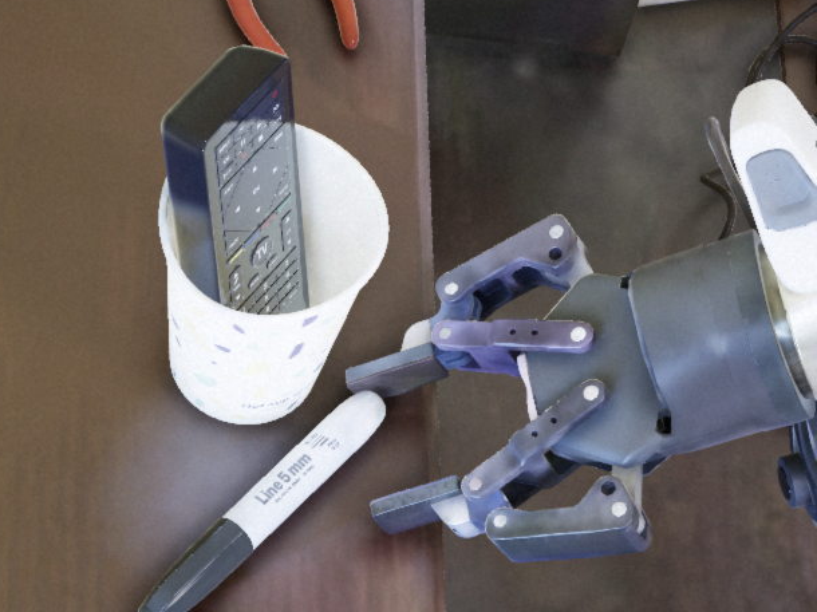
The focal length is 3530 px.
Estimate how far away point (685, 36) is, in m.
1.845
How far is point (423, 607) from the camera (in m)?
1.383
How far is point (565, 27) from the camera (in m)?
1.805
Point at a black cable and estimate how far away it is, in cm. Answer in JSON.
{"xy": [757, 72], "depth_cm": 180.2}
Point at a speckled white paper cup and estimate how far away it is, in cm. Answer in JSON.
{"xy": [343, 209], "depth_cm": 137.0}
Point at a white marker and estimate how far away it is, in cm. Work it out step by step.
Location: (320, 457)
Edge pixels: (293, 449), (323, 480)
Size in the image = √((323 - 293)² + (480 - 449)²) = 43 px
Real size ≈ 1.7 cm
Depth = focal length · real size / size in the image = 3530 · 1.7 / 43 = 139.6 cm
